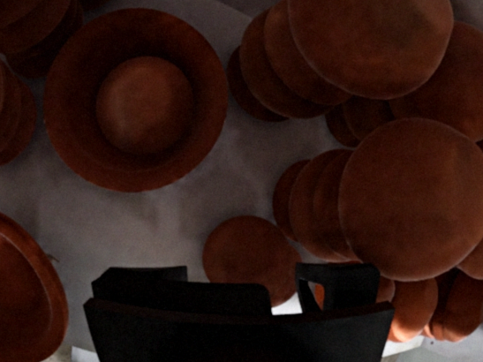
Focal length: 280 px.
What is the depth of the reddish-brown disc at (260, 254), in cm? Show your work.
True size ≈ 6.5 cm
Edge pixels: (204, 243), (292, 261)
Size in the image = √((292 − 204)² + (261 − 243)²) = 90 px
Depth = focal length × true size / size in the image = 280 × 6.5 / 90 = 20.2 cm
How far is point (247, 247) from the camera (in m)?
0.180
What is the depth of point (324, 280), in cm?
11.2
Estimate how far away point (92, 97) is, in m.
0.166
